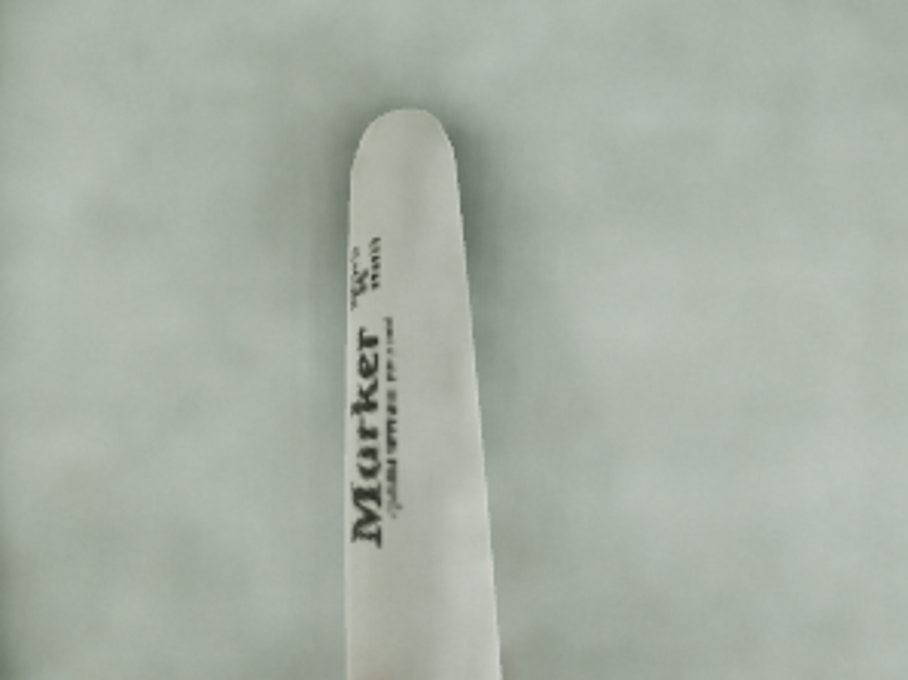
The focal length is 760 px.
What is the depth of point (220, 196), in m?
0.13
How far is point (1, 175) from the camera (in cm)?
12.9
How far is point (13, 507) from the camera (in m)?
0.13
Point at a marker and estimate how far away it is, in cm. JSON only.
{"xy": [418, 440], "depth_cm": 8.9}
